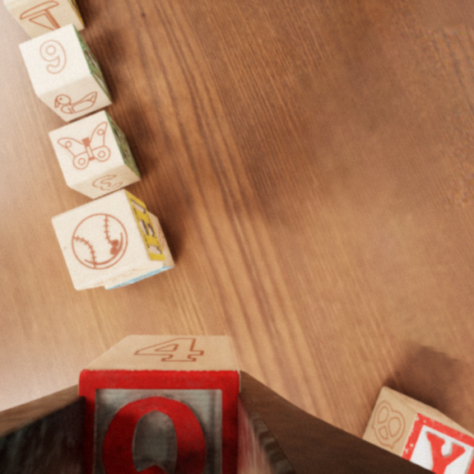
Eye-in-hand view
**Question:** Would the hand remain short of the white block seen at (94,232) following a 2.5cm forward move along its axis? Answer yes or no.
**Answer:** yes

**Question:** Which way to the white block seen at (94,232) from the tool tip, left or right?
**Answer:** left

